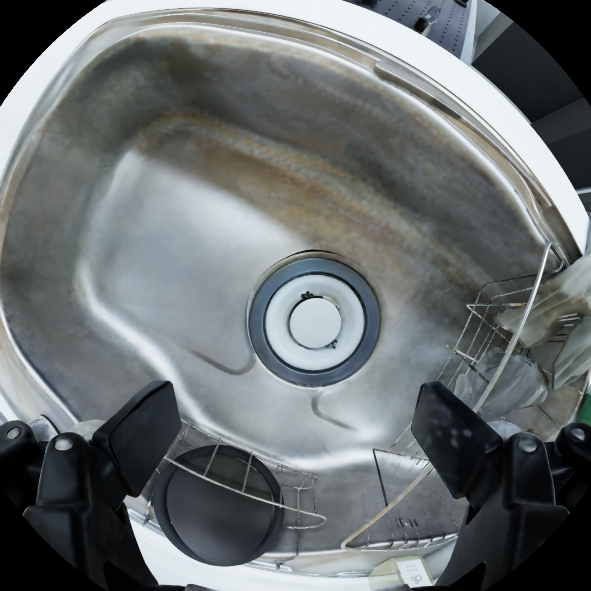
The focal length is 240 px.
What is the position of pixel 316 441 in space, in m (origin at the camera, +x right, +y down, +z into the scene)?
(0.034, 0.231, 0.334)

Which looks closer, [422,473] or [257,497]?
[422,473]

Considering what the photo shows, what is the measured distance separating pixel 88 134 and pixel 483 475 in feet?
1.383

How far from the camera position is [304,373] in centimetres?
34.2

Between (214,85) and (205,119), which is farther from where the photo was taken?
(205,119)

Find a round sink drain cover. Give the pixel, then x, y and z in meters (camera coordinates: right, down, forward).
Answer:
[304,322], at (0.012, 0.039, 0.342)

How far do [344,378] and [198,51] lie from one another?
0.433 meters

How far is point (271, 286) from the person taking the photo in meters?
0.323

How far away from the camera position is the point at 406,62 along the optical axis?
95mm

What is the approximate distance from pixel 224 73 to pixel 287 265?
0.243 metres

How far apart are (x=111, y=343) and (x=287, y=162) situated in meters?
0.357

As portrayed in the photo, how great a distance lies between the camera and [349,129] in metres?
0.178

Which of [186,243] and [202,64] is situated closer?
[202,64]

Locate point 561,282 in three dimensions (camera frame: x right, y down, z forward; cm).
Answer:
(25.7, -1.3, 13.0)

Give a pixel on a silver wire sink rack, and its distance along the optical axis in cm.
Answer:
(528, 305), 12.9 cm

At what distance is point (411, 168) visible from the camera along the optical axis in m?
0.169

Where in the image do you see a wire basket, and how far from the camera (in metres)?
(282, 466), 0.267 metres

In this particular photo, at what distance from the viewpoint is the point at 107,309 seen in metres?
0.306

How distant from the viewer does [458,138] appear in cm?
11.2

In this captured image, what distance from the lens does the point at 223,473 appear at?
0.753ft
